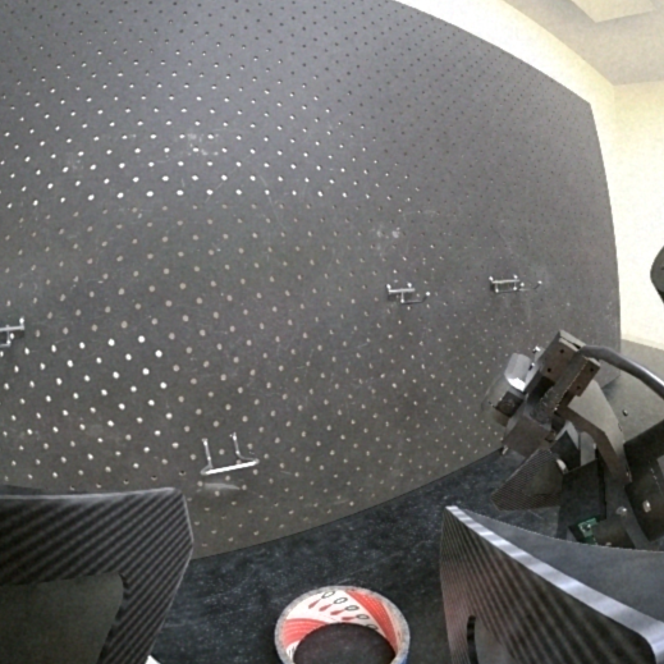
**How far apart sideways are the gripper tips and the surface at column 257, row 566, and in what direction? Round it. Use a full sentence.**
I need to move sideways to line up with the surface at column 257, row 566, and the move is 4 inches left.

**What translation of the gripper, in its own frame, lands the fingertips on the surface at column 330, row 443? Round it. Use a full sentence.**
The fingertips will meet the surface at column 330, row 443 after a gripper-frame move of 1 inch left, 3 inches down and 11 inches forward.

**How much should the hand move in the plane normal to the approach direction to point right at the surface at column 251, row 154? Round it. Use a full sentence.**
The sideways and vertical offset from the gripper's axis to the surface at column 251, row 154 is 4 inches left and 7 inches up.

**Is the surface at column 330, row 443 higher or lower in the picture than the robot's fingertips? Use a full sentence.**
The surface at column 330, row 443 is higher in the picture.

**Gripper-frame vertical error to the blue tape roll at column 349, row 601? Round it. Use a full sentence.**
The TCP, moving up or down in the gripper frame to center on the blue tape roll at column 349, row 601, needs to go 6 inches down.

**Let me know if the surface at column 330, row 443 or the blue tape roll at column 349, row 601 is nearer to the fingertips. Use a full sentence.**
Between the surface at column 330, row 443 and the blue tape roll, the closer to the fingers is the blue tape roll.

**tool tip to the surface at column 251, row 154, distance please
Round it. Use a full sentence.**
From the end effector fingertips to the surface at column 251, row 154 it is 12 inches.

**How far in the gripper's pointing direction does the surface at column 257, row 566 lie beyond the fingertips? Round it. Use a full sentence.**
Measured along the approach axis, the fingertips are short of the surface at column 257, row 566 by 8 inches.

